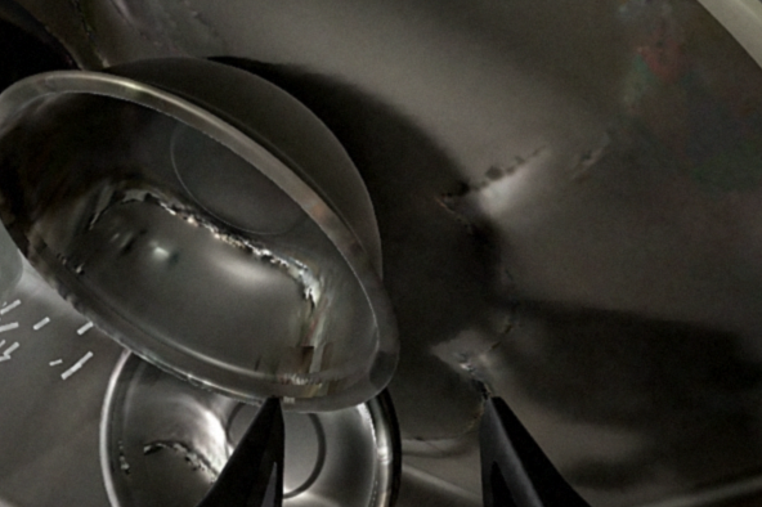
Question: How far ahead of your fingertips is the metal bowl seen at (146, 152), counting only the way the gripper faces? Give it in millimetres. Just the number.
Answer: 106

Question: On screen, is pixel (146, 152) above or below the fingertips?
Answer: above

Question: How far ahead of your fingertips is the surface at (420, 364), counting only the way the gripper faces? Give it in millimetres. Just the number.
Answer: 92

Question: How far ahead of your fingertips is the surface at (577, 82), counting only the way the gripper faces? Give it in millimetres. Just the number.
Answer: 49

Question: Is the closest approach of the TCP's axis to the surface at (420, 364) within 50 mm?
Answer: no

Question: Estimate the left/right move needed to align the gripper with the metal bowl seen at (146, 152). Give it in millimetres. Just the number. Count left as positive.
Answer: 90

